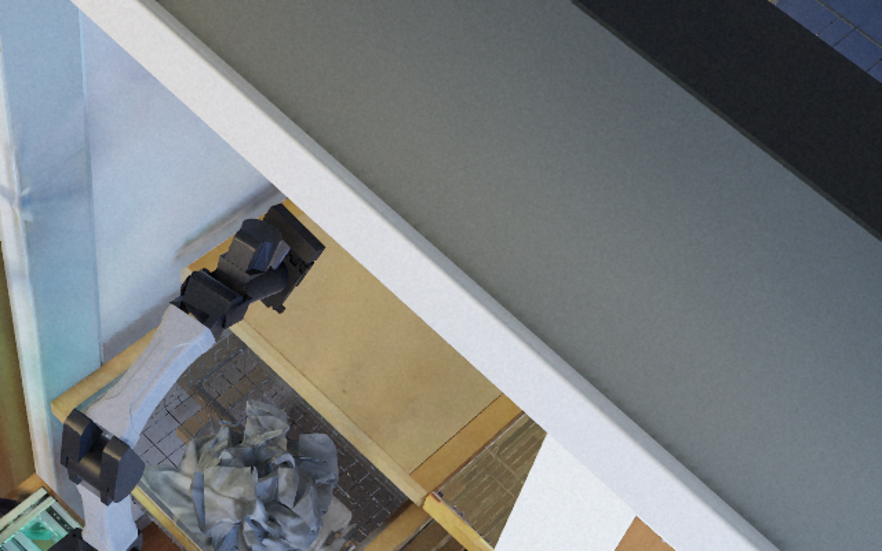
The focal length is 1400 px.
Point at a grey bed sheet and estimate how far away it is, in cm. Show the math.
Position in the image: (279, 499)
Opposite edges: (198, 460), (326, 511)
Size in the image = sqrt((326 - 198)^2 + (511 - 460)^2) = 138 px
Real size ≈ 24.4 cm
Depth = focal length * real size / size in the image = 1400 * 24.4 / 138 = 247.5 cm
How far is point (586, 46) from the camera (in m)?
0.988
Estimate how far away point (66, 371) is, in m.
2.410
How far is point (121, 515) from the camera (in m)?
1.936
